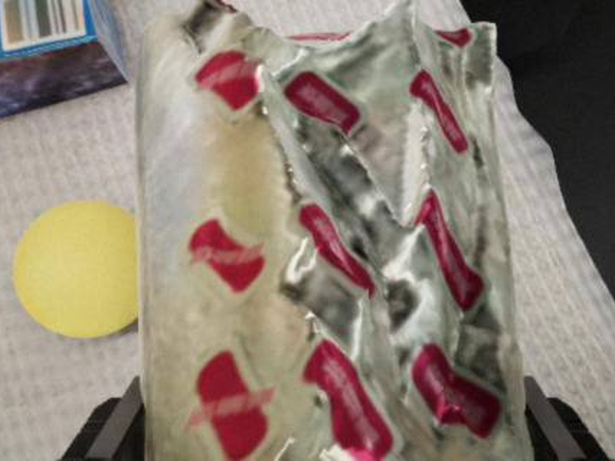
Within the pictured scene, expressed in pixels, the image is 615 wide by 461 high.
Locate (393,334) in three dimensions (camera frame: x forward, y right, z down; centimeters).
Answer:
(13.6, 1.7, 2.1)

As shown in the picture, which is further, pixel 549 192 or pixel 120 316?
pixel 549 192

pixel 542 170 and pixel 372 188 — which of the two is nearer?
pixel 372 188

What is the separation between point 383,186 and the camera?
0.150 m

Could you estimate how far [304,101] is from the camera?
0.518ft

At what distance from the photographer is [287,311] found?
0.416 ft

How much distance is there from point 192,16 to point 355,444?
109 mm

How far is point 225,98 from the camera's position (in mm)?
152

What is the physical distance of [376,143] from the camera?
0.154m

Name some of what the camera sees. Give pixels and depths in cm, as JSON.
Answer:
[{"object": "yellow ball", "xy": [84, 271], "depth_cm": 29.0}]

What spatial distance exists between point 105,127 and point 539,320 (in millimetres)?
244

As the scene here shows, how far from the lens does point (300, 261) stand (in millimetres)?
131

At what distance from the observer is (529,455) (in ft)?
0.433

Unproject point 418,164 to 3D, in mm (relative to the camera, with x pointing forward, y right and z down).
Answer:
(150, 24, -14)

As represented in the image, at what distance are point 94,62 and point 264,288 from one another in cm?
25.5

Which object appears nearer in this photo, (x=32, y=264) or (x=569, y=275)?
(x=32, y=264)

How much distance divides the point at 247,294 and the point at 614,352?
253 mm

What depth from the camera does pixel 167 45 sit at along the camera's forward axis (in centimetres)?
16.7
